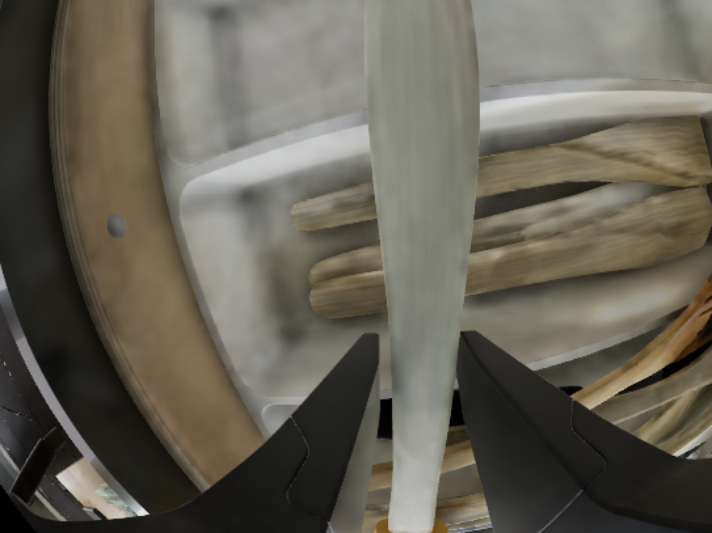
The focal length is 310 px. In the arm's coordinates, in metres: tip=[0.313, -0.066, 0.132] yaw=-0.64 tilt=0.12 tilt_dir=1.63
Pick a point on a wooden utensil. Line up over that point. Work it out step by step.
Wooden utensil: at (649, 228)
Where the gripper would land: (411, 275)
Offset right in the picture ≈ 0.119 m
Offset up in the picture ≈ 0.024 m
Picture right, in the arm's axes = (cos(yaw), sin(yaw)) = (cos(-0.64), sin(-0.64)) = (0.802, -0.597)
Picture up, in the arm's axes = (-sin(yaw), cos(yaw)) = (0.597, 0.802)
Move = offset right × picture right + offset up × picture up = 0.119 × (0.802, -0.597) + 0.024 × (0.597, 0.802) = (0.110, -0.052) m
New position = tip + move = (0.313, -0.066) + (0.110, -0.052) = (0.423, -0.118) m
Length of the move = √(0.110² + (-0.052)²) = 0.122 m
Lined up before moving (within 0.02 m)? 0.122 ≥ 0.02, so no
